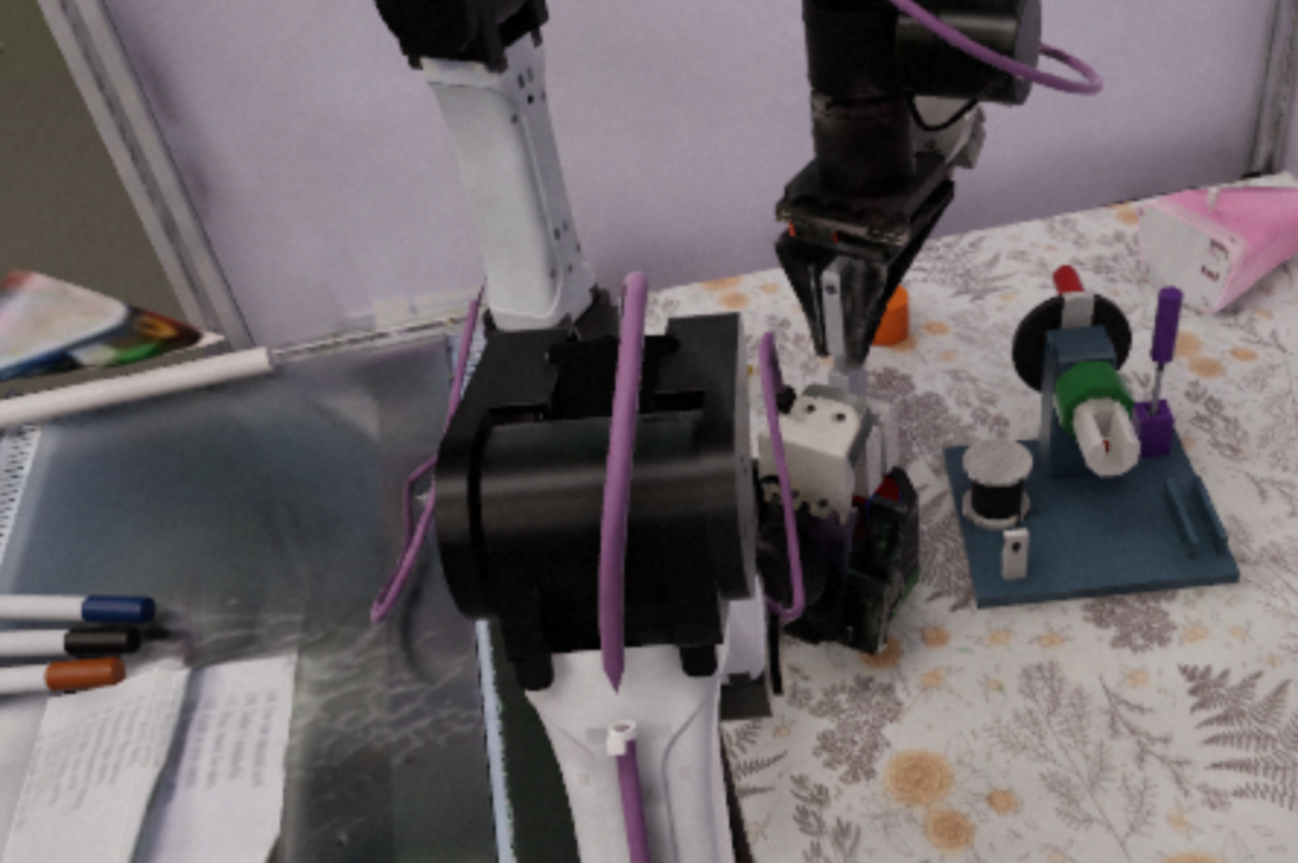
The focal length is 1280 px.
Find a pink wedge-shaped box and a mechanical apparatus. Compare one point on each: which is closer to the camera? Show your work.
Pink wedge-shaped box: at (1197, 234), depth ≈ 110.6 cm
Mechanical apparatus: at (1025, 517), depth ≈ 93.5 cm
Depths: 93.5 < 110.6
Answer: mechanical apparatus
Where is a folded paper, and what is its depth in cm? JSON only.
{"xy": [123, 811], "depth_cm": 78.4}
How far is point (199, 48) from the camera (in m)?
1.033
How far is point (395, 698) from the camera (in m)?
0.853
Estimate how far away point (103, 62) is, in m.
0.998
